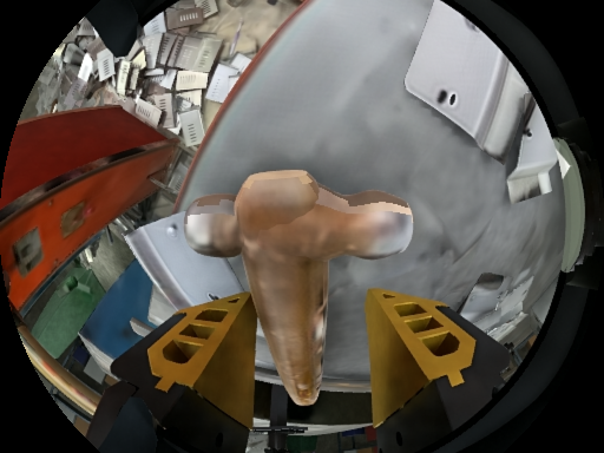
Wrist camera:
depth reading for the spot at <457, 74> = 5.1 centimetres.
depth reading for the silver component located at <491, 319> = 11.9 centimetres.
depth reading for the silver clip located at <478, 301> = 11.7 centimetres.
